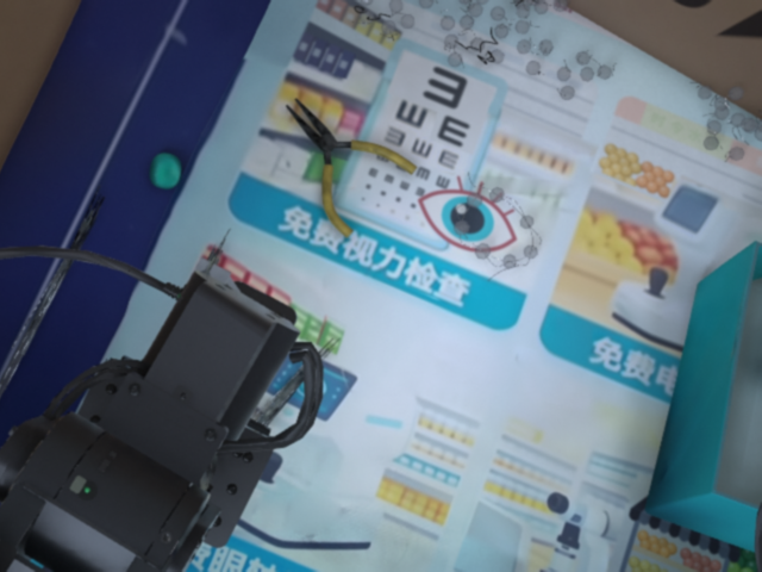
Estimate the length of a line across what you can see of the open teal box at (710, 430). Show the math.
Real span ≈ 21.1 cm
Edges: (699, 532), (729, 259)
Span in pixels = sqrt((729 - 699)^2 + (532 - 259)^2) = 275 px
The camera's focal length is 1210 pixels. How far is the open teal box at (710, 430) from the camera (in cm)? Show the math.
Distance = focal length * real span / span in pixels = 1210 * 21.1 / 275 = 92.8 cm
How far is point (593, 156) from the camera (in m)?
1.028
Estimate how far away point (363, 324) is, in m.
0.963
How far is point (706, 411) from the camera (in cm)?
88.6
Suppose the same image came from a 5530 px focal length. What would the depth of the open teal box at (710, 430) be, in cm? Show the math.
Distance = focal length * real span / span in pixels = 5530 * 21.1 / 275 = 424.3 cm
